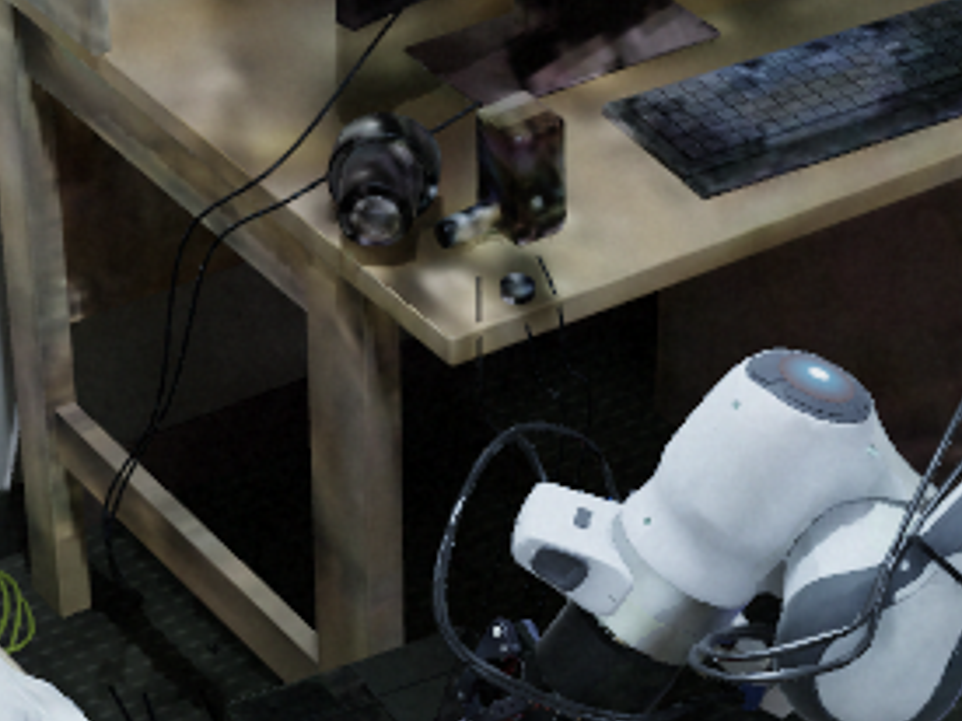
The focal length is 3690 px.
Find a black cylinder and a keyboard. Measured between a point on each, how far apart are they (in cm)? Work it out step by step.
Black cylinder: pixel (390, 197), depth ~ 303.2 cm
Keyboard: pixel (865, 64), depth ~ 332.1 cm
Offset across the image ~ 44.4 cm
Depth offset = 332.1 - 303.2 = 28.9 cm
Straight-line distance = sqrt(offset across the image**2 + depth offset**2) = sqrt(44.4**2 + 28.9**2) = 53.0 cm
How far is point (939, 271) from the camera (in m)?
3.711
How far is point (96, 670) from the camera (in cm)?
387.6
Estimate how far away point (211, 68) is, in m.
3.341
